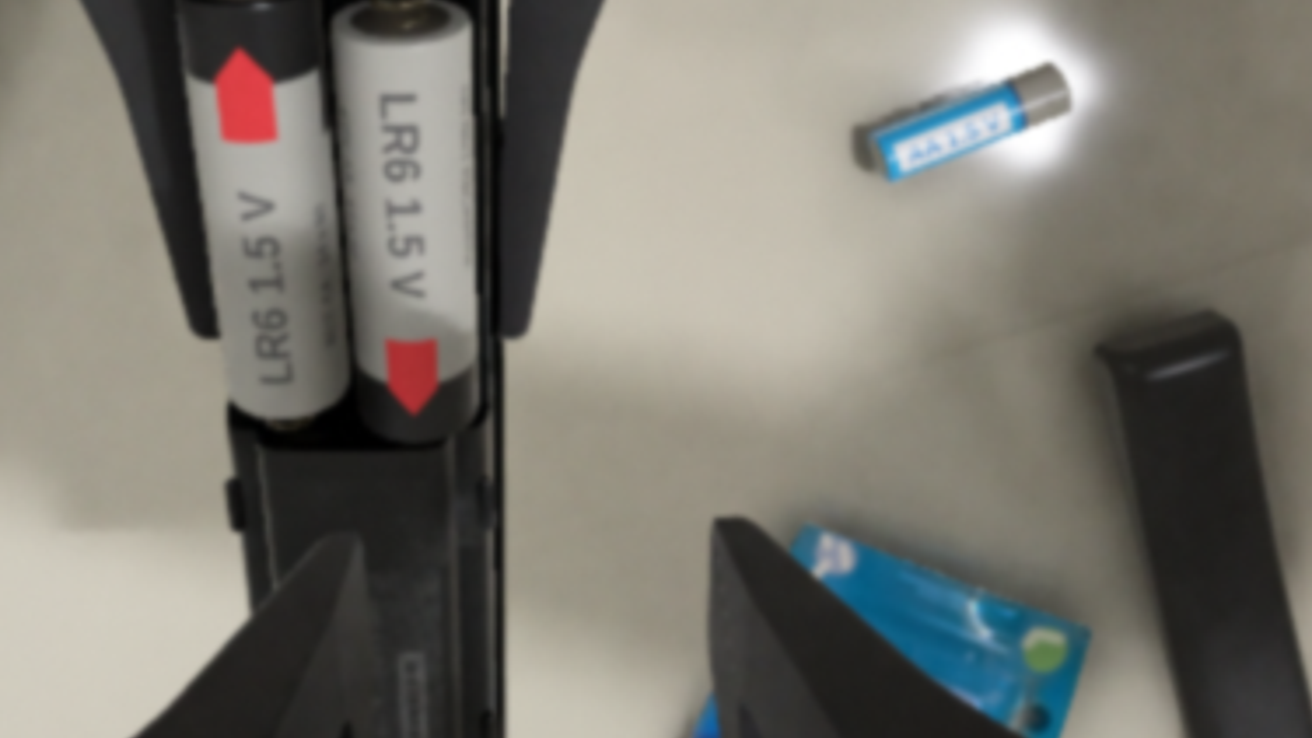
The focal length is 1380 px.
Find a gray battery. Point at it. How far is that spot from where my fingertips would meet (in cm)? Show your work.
Where the fingertips would meet: at (538, 585), depth ≈ 11.5 cm
Gray battery: at (393, 190), depth ≈ 14.0 cm
Ahead = object depth - fingertip depth = 14.0 - 11.5 = 2.5 cm
Right of the fingertips ≈ -1.4 cm
Down from the fingertips ≈ -3.4 cm
Distance = √(ahead² + right² + down²) = √(2.5² + (-1.4)² + (-3.4)²) = 4.4 cm
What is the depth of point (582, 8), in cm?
15.1
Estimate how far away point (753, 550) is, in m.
0.10
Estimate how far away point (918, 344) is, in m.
0.37
